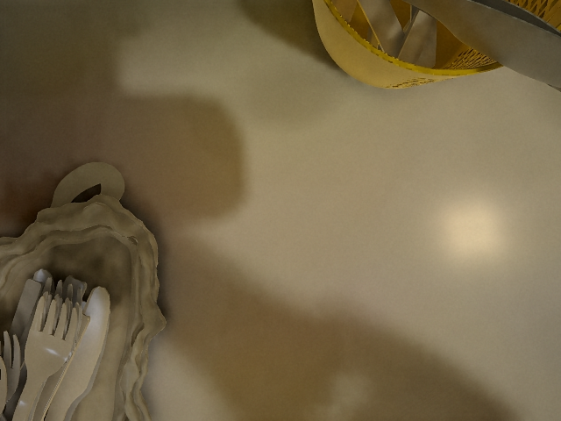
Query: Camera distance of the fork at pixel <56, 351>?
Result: 248 millimetres
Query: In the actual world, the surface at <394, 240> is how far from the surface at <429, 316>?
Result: 50 millimetres
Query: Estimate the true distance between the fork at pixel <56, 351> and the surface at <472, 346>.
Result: 238 millimetres
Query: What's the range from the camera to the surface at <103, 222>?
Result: 250 millimetres
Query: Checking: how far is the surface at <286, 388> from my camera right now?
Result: 275 millimetres
